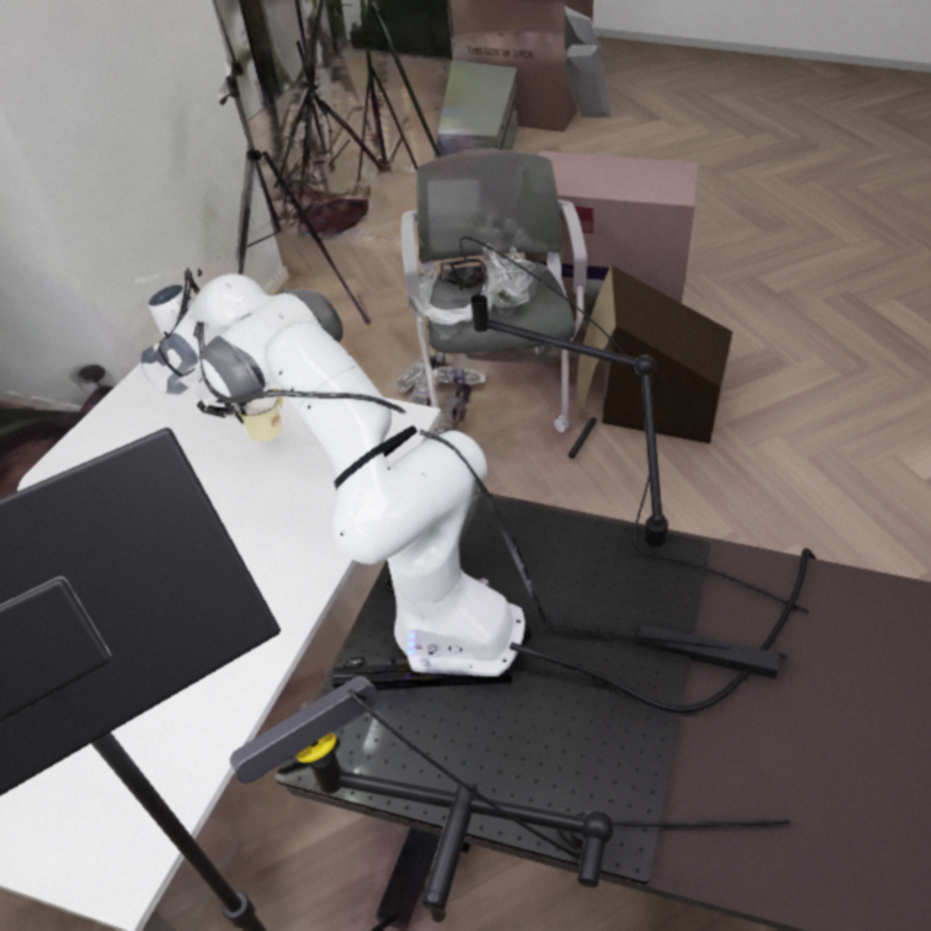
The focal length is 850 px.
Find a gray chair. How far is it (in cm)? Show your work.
Location: (525, 207)
Endpoints: (401, 226), (581, 231)
Apparent size = sqrt((581 - 401)^2 + (231 - 226)^2) = 180 px
True size ≈ 59.2 cm
Depth = focal length * true size / apparent size = 850 * 59.2 / 180 = 279.6 cm
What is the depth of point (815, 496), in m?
2.838
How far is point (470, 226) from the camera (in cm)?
290.2
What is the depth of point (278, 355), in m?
1.182
